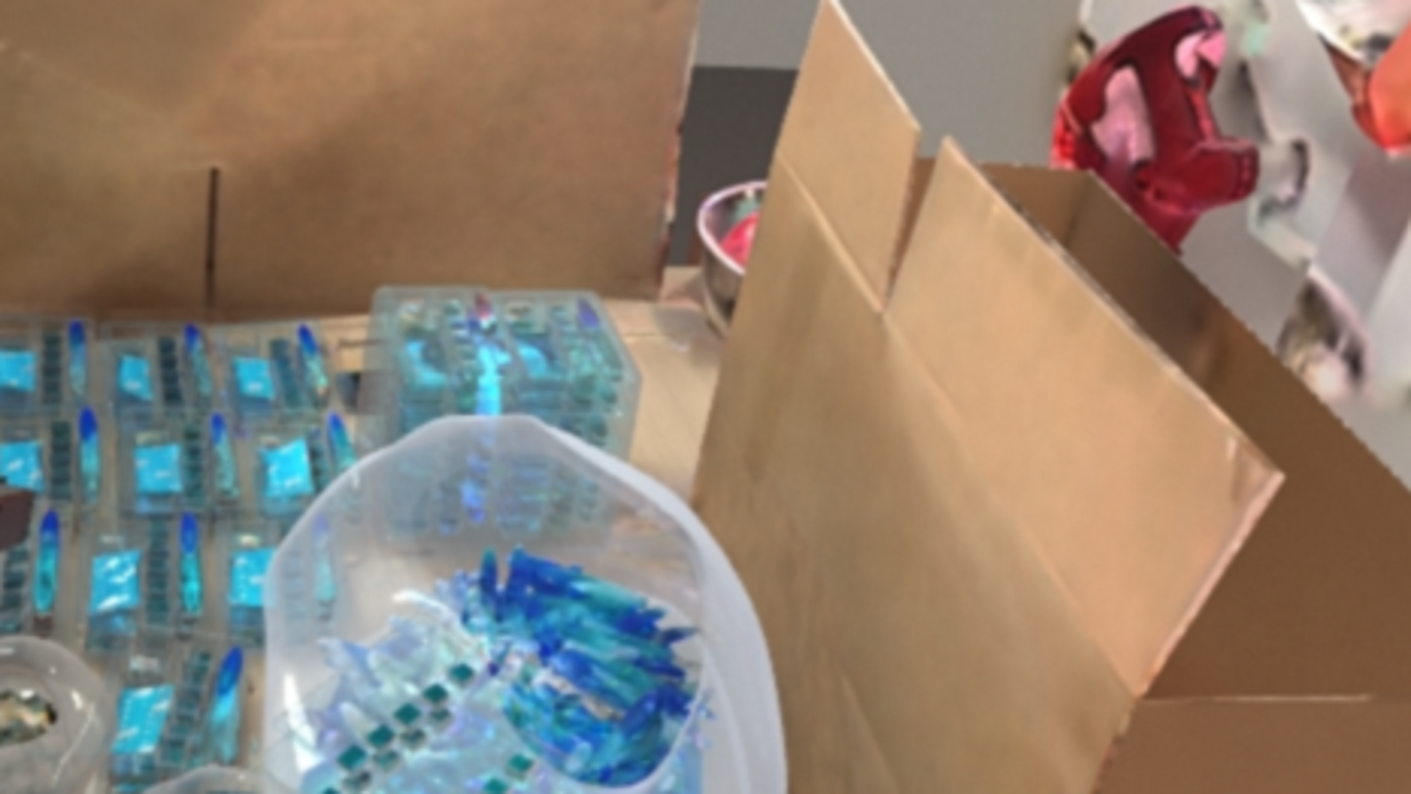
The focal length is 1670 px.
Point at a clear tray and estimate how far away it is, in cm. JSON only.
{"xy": [155, 346], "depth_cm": 168.1}
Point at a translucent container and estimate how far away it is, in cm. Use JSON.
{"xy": [358, 750], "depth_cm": 119.7}
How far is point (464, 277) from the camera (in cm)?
188.6
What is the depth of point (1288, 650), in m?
1.22
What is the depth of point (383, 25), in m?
1.66
